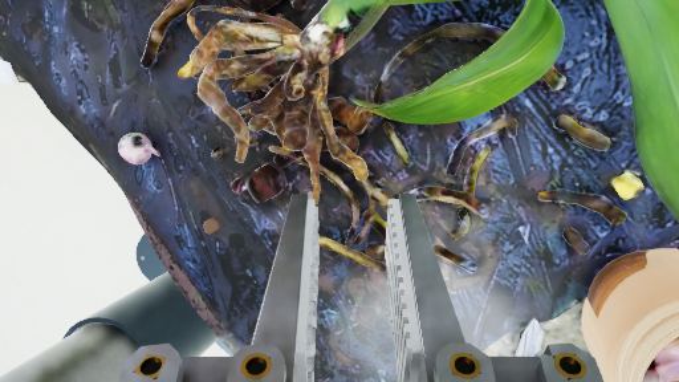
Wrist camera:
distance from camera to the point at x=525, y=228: 30.8 cm
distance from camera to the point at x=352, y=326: 34.1 cm
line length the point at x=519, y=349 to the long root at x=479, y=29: 18.7 cm
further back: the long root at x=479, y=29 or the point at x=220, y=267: The point at x=220, y=267
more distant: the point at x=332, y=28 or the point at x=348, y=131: The point at x=348, y=131
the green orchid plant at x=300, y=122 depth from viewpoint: 28.1 cm
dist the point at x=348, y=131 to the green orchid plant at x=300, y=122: 3.8 cm
